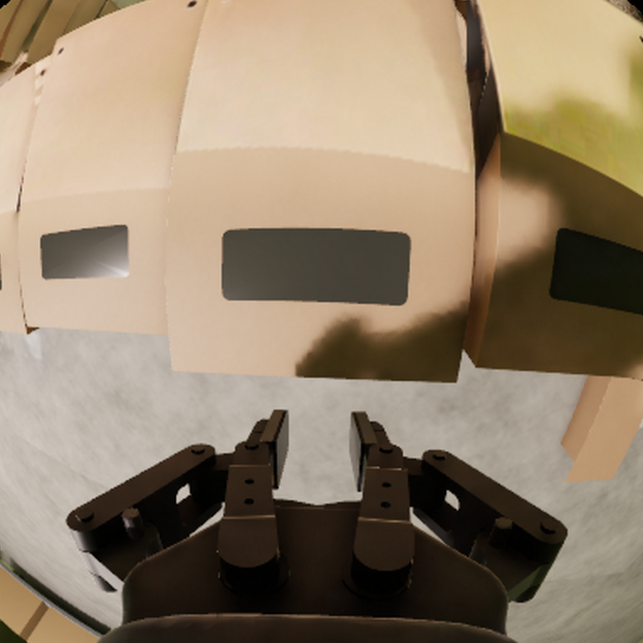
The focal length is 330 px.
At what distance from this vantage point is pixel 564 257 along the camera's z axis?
111mm

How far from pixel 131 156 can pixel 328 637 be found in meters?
0.21

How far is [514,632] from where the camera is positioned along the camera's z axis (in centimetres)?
65.0

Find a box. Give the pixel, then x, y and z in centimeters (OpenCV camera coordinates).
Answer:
(615, 430), at (49.3, 16.0, 37.0)

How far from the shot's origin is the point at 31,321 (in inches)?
6.87

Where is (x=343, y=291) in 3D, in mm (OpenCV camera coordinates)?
(9, -13, 137)

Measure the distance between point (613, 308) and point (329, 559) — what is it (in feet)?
0.52

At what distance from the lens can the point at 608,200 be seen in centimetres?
10.2

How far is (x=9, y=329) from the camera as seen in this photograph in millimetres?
182

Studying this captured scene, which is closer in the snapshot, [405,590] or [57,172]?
[405,590]

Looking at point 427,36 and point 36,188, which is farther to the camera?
point 36,188

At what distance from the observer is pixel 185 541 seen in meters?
0.06

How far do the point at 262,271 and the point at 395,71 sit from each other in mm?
114

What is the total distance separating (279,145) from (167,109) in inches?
3.21

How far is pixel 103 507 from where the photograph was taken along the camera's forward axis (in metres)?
0.06

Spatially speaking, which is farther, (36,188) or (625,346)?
(36,188)

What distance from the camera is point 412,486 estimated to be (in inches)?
3.91

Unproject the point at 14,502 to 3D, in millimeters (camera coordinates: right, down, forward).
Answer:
(-1381, 739, 833)
